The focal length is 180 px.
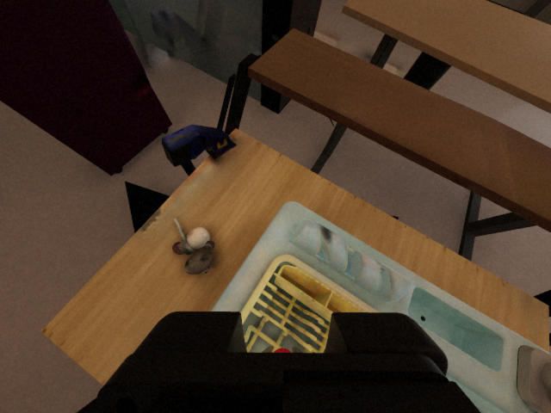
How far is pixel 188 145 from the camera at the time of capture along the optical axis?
0.258 meters

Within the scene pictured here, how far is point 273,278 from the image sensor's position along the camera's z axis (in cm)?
22.9

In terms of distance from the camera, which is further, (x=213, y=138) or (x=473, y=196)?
(x=473, y=196)

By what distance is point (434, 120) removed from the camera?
28.8 centimetres

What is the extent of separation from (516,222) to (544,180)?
3.497 ft

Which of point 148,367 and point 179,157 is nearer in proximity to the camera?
point 148,367

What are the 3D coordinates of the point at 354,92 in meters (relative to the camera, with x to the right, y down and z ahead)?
(0.130, -0.188, 0.296)

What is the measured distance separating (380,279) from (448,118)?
0.307 meters

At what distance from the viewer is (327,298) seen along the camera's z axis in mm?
172

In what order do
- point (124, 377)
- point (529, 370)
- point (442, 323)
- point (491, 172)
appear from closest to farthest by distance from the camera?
point (124, 377)
point (529, 370)
point (442, 323)
point (491, 172)

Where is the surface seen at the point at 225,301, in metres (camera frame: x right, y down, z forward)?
(-0.046, 0.089, 0.169)

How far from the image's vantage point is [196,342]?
3.7cm

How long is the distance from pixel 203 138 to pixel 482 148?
42.4 centimetres

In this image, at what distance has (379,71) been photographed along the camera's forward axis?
322mm

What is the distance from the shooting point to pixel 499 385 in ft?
0.537

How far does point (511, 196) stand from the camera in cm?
24.7
